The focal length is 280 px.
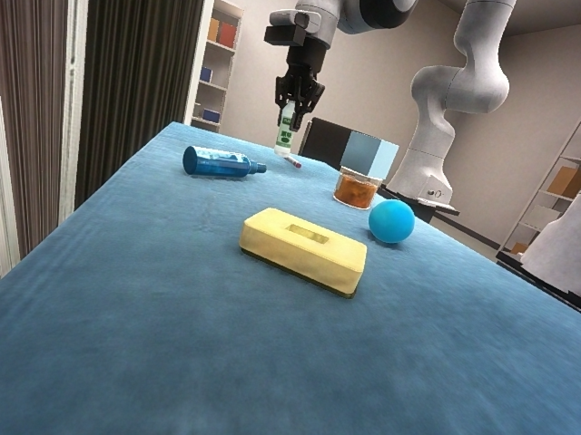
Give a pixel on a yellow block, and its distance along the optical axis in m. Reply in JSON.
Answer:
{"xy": [303, 258], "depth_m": 0.227}

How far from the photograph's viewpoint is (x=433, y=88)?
79.6cm

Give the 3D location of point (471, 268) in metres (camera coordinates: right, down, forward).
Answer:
(0.265, 0.075, 0.405)

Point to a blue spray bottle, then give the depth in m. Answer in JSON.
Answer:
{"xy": [227, 169], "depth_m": 0.439}

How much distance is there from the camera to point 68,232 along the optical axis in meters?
0.20

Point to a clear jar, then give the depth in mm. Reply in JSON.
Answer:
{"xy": [359, 197], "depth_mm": 529}

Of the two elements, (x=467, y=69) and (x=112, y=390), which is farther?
(x=467, y=69)

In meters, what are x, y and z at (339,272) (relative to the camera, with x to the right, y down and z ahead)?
(0.039, 0.044, 0.220)

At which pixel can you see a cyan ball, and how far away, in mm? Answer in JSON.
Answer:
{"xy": [388, 220], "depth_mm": 368}

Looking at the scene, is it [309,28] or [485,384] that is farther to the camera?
[309,28]

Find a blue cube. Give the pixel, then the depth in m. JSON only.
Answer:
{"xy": [378, 159], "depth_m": 0.513}

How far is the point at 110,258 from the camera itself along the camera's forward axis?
0.19 meters

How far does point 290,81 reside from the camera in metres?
0.58

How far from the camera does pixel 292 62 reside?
0.55 meters

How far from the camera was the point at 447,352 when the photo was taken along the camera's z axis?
0.20m

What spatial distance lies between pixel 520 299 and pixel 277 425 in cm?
37.3

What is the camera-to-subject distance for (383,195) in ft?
3.00

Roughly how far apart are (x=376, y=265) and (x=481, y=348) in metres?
0.12

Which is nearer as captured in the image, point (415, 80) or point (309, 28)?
point (309, 28)

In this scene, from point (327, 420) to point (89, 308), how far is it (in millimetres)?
132

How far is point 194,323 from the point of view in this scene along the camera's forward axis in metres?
0.16

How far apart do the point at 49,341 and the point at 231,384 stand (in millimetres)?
83
